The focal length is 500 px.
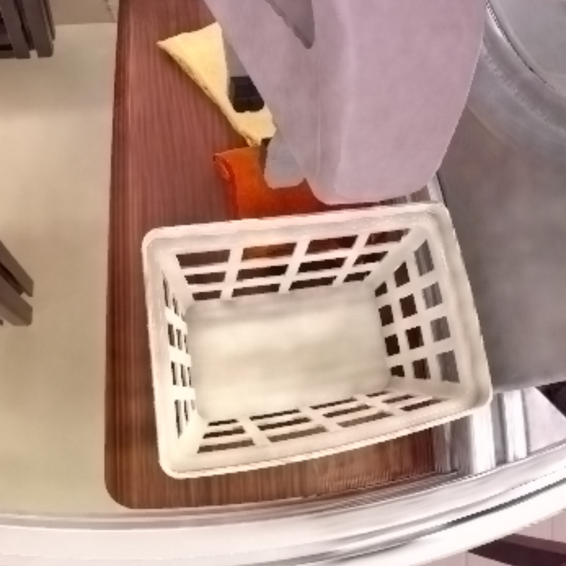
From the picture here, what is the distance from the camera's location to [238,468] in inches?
7.17

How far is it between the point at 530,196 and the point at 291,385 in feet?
0.487

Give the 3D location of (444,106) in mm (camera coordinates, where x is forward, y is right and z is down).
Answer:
(126, 46, -45)

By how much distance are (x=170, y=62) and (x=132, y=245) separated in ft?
0.430

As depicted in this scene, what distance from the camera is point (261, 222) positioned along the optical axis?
0.215 m

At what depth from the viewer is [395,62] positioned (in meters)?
0.111

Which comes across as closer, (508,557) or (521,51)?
(521,51)

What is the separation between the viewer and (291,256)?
0.240 meters

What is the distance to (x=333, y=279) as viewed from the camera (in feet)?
0.931

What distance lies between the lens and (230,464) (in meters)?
0.191

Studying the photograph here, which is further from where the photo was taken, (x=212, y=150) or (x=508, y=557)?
(x=508, y=557)

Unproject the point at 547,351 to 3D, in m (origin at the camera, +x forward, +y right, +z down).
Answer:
(0.198, 0.116, 0.033)

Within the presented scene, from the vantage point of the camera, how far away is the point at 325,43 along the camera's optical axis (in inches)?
4.25

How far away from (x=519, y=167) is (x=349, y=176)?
119mm

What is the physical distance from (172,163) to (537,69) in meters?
0.215

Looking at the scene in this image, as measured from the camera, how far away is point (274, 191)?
260 millimetres

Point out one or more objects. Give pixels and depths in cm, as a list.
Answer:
- white plastic basket (292, 361): 26.4 cm

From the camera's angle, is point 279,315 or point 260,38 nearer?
point 260,38
